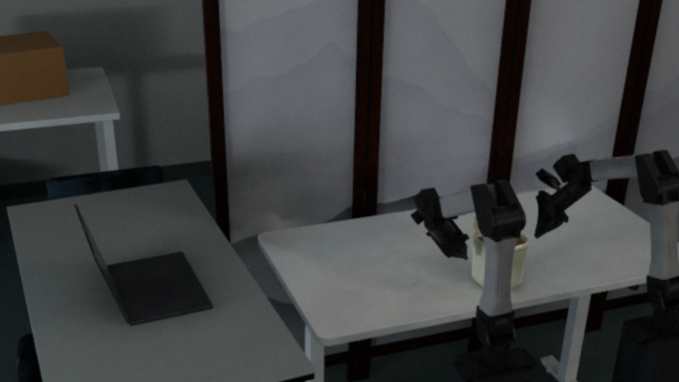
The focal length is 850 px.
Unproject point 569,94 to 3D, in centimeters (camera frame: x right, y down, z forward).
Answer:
(79.8, -33.3, 296.7)

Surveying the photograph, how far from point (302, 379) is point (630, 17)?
1761 millimetres

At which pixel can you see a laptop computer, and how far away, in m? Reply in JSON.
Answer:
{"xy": [174, 296], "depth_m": 2.256}

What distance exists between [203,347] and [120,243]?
622 millimetres

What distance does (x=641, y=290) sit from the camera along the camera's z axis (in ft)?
11.455

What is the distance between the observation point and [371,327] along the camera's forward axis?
2.195m

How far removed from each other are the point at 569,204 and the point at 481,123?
1.885 feet

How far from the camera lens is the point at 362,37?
2.601m

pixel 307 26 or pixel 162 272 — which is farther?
pixel 307 26

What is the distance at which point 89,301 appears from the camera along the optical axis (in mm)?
2252

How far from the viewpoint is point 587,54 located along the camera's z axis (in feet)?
9.591

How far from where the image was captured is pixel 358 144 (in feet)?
9.007

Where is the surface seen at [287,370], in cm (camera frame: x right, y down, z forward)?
(-12.2, 42.4, 199.0)

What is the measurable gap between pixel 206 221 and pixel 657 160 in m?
1.348

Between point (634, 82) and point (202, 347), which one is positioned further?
point (634, 82)

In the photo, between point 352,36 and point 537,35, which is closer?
point 352,36

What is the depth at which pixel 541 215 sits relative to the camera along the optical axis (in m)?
2.453

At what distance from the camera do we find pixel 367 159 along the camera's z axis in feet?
9.124
